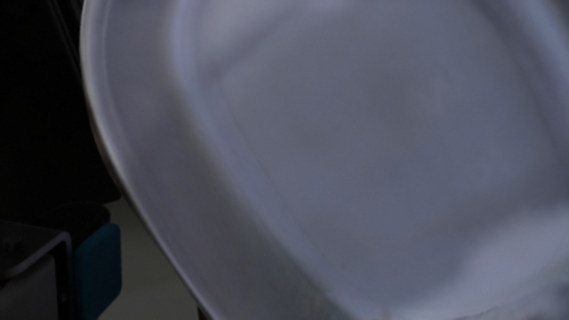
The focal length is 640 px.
the surface at (225, 196) camera distance (cm):
21
3D dist the surface at (5, 145) to the surface at (82, 304) (cm):
73
the surface at (5, 145) range from camera (cm):
81
distance from the surface at (141, 16) to the surface at (87, 42) (cm):
2
